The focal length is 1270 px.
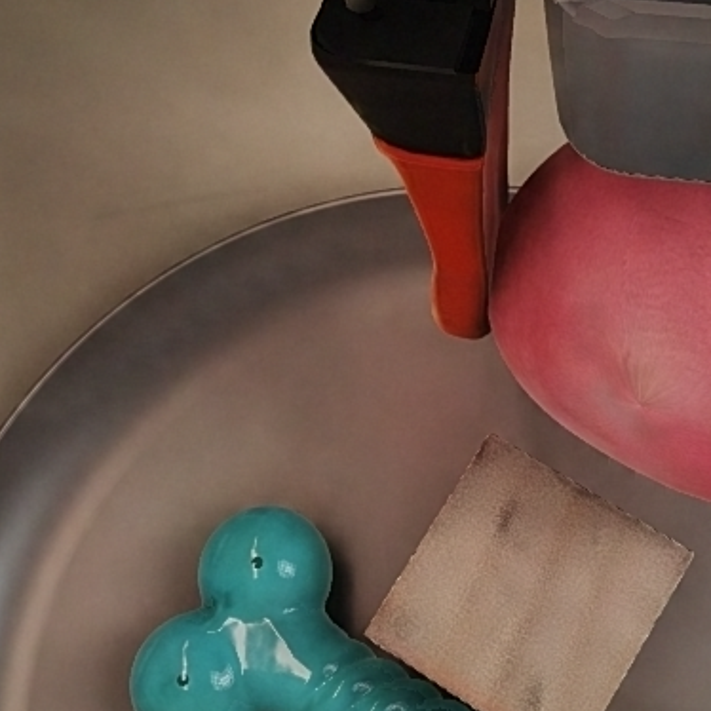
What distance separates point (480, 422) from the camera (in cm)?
31.4

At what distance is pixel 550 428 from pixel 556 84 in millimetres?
207

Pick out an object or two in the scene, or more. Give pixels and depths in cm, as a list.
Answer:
- plain wooden block (508, 613): 25.1 cm
- turquoise toy bone (307, 664): 27.6 cm

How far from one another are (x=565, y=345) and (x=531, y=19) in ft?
0.53

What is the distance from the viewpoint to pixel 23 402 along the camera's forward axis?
31.3cm

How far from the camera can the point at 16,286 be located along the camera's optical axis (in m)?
0.34

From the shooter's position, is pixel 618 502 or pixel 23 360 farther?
pixel 23 360

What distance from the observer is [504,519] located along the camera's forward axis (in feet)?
0.84

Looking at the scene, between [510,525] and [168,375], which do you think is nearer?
[510,525]

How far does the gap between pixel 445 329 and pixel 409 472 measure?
7.8cm

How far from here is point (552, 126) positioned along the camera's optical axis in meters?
0.34

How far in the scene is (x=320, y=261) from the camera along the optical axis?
1.068ft

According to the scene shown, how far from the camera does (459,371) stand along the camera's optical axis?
0.32 metres

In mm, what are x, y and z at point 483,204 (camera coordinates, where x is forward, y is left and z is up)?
(210, -21, 25)

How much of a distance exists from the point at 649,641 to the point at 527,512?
6.1cm

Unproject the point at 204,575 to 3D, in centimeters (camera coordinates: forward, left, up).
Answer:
(28.6, 3.4, -4.9)

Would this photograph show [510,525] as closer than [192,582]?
Yes

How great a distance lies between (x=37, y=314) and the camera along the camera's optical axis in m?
0.34
